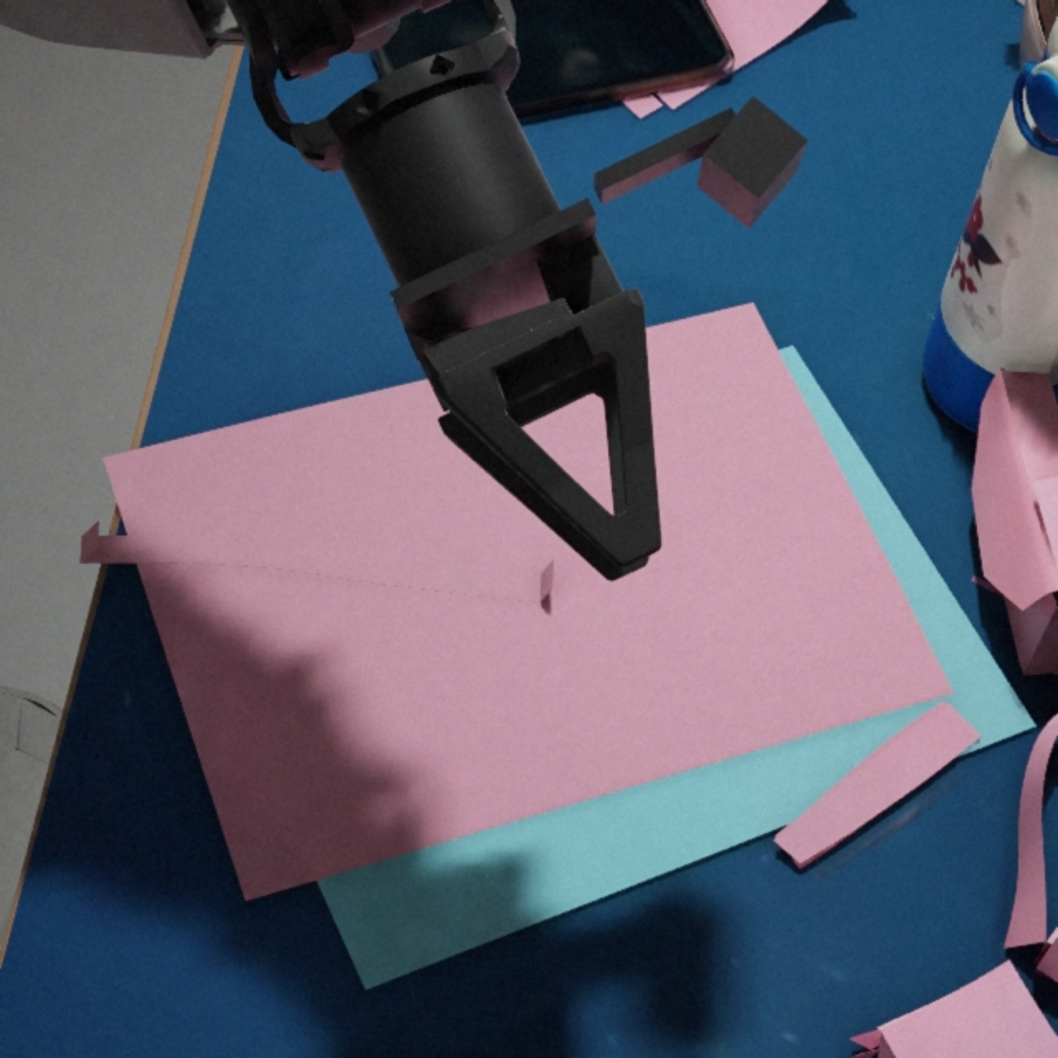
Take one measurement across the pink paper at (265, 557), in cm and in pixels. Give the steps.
Real size ≈ 19.4 cm
Opposite edges: (81, 542), (553, 581)
Apparent size = sqrt((553 - 81)^2 + (581 - 542)^2) = 474 px
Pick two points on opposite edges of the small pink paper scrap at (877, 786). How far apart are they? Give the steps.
Real size ≈ 2.0 cm
Opposite edges: (859, 763), (890, 804)
Apparent size = sqrt((890 - 859)^2 + (804 - 763)^2) = 51 px
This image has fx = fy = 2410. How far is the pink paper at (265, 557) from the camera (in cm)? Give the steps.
Distance = focal length * real size / apparent size = 2410 * 19.4 / 474 = 98.6 cm
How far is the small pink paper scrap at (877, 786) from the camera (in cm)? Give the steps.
Distance = focal length * real size / apparent size = 2410 * 2.0 / 51 = 94.5 cm
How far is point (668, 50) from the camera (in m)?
1.17
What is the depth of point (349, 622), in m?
0.98
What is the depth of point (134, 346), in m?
1.98
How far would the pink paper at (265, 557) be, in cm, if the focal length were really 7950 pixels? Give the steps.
Distance = focal length * real size / apparent size = 7950 * 19.4 / 474 = 325.4 cm
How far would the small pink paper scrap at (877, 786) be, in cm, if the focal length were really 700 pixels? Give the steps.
Distance = focal length * real size / apparent size = 700 * 2.0 / 51 = 27.5 cm
